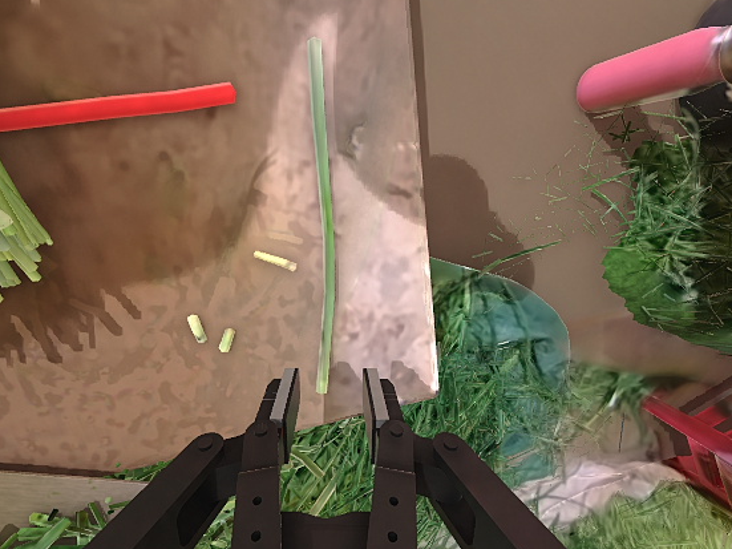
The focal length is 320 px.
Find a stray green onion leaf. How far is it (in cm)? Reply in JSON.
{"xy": [316, 87], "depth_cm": 18.6}
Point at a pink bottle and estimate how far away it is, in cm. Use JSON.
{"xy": [683, 60], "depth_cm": 37.9}
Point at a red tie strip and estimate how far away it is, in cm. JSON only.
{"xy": [75, 114], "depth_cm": 17.3}
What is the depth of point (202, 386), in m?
0.225
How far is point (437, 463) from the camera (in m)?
0.109
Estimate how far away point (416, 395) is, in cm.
25.3
